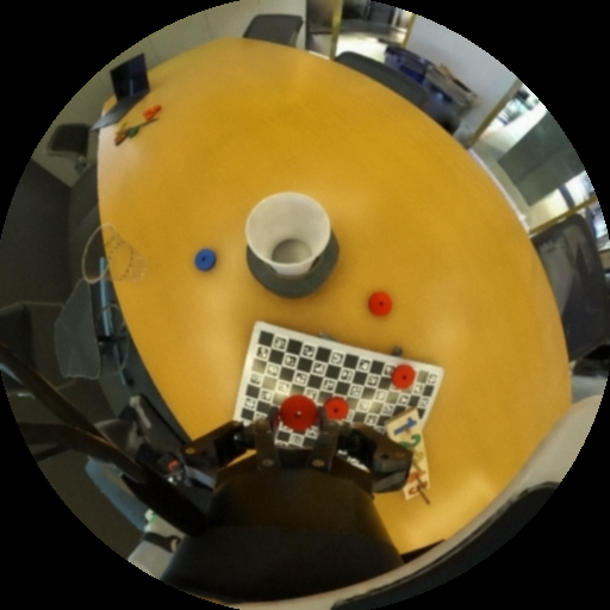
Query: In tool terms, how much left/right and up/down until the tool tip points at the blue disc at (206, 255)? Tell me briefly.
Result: Roughly 5.9 inches left and 7.6 inches up.
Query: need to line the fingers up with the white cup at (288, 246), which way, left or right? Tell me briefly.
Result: Left, I think.
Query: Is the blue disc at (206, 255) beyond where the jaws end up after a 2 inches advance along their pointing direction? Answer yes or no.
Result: yes
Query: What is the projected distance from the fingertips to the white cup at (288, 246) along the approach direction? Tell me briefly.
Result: 4.3 inches ahead.
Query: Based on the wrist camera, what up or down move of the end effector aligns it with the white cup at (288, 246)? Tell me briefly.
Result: Should be 8.0 inches up.
